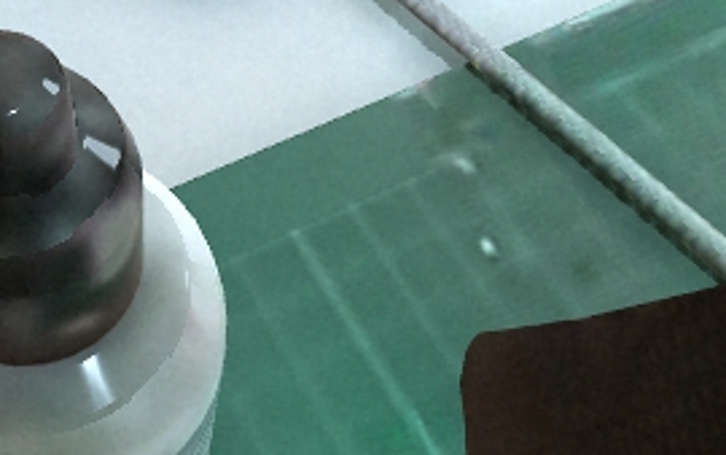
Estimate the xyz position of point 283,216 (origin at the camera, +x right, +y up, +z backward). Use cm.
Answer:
(-1.2, 0.2, -16.9)

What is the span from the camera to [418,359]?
0.531ft

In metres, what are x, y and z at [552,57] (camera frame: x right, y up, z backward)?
(0.030, 0.028, -0.191)

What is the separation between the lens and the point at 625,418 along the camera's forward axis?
65mm

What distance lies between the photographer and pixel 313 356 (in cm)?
15.9

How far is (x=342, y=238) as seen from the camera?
0.169 meters

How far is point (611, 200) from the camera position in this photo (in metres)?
0.180

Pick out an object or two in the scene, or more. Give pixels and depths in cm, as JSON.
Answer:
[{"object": "wooden stick", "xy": [498, 65], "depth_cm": 18.3}]

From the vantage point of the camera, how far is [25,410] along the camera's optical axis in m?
0.090

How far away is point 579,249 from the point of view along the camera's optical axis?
17.5 centimetres

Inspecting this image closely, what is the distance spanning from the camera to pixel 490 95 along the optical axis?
18.6 cm
